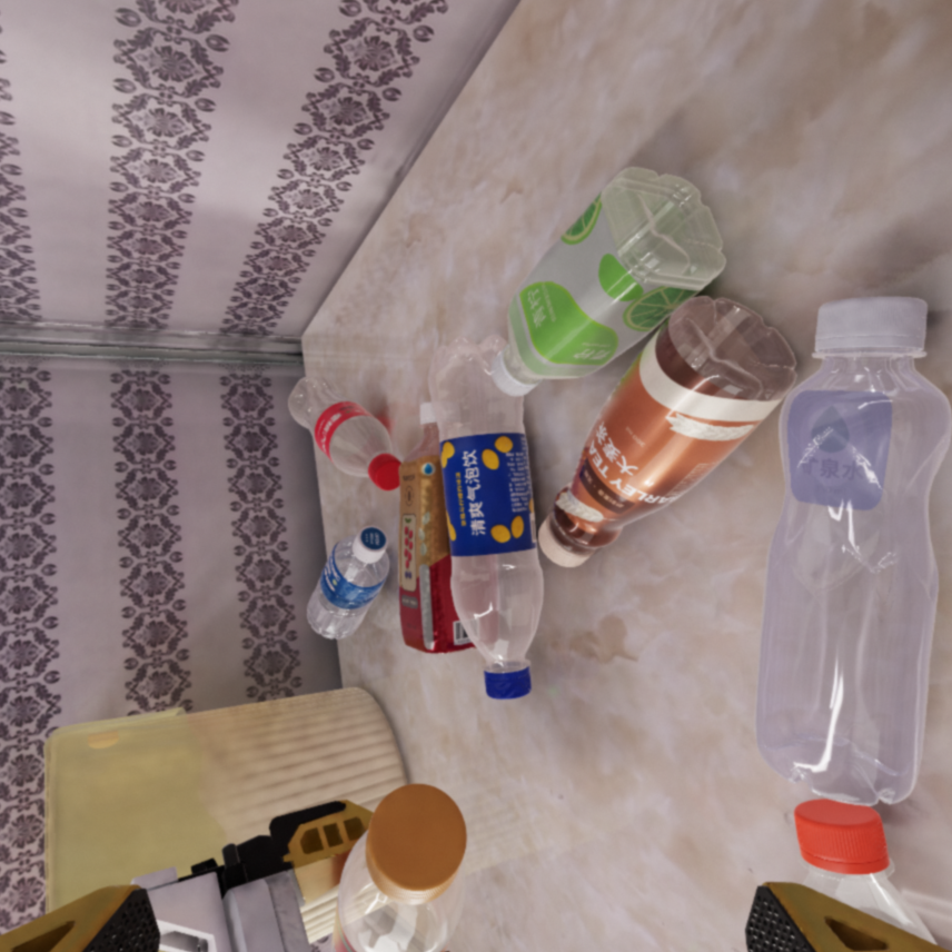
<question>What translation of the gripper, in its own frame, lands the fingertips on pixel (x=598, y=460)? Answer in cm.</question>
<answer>Right by 6.3 cm / down by 1.7 cm / forward by 21.7 cm.</answer>
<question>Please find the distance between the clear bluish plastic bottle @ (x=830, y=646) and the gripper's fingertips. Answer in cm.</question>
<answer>17.2 cm.</answer>
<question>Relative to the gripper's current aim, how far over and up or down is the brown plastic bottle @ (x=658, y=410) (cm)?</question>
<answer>Right by 8.0 cm / up by 1.7 cm.</answer>
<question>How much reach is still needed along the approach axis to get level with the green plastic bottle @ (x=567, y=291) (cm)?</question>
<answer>26.0 cm.</answer>
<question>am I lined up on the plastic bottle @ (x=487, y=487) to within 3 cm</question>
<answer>No.</answer>
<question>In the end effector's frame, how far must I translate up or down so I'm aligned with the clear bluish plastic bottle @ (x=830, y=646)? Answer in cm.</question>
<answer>Down by 4.2 cm.</answer>
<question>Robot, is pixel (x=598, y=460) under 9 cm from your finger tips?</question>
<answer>No.</answer>
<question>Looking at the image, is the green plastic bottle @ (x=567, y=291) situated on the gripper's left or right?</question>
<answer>Right.</answer>
